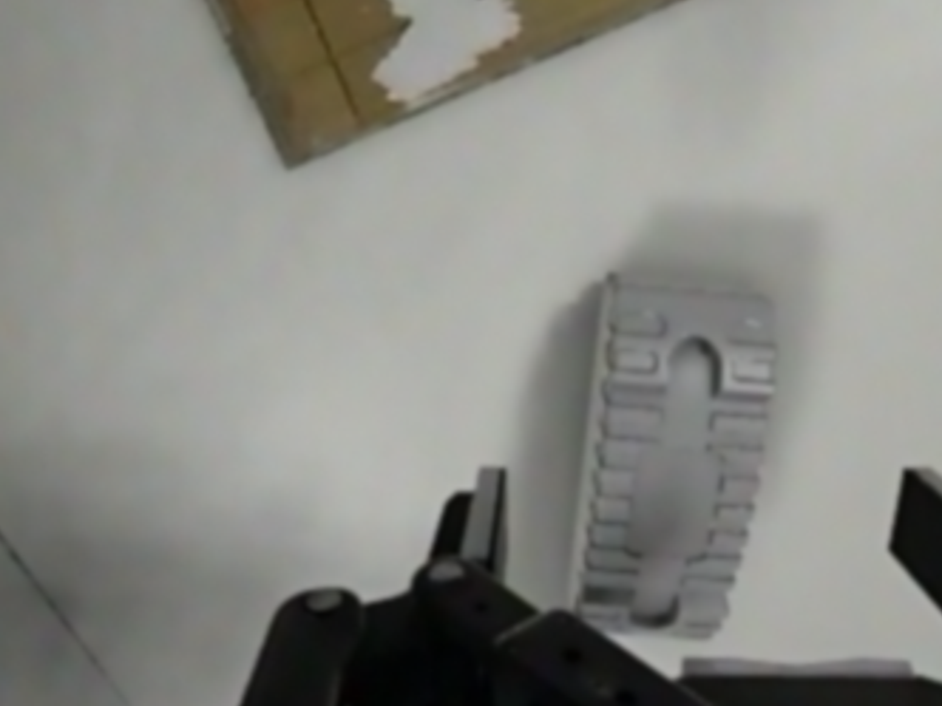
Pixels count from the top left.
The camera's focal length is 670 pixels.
Input: is the grey arched block thinner than 4 cm across
(yes/no)
Output: no
Input: Range to the grey arched block? Tell me briefly.
Output: Depth: 21.7 cm.
Input: What length does the grey arched block have? Tell me briefly.
Output: Maybe 13.3 cm.
